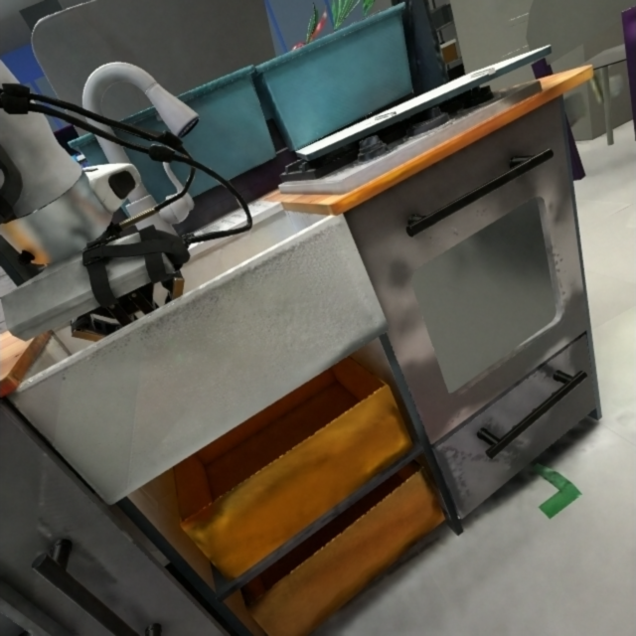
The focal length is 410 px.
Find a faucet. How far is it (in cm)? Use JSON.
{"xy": [105, 79], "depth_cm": 46.2}
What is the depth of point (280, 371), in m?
0.437
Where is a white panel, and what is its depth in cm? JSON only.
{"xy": [396, 114], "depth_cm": 45.0}
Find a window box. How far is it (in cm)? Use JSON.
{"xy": [361, 64], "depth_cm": 62.0}
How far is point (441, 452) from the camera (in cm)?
58.1
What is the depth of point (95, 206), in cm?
36.1
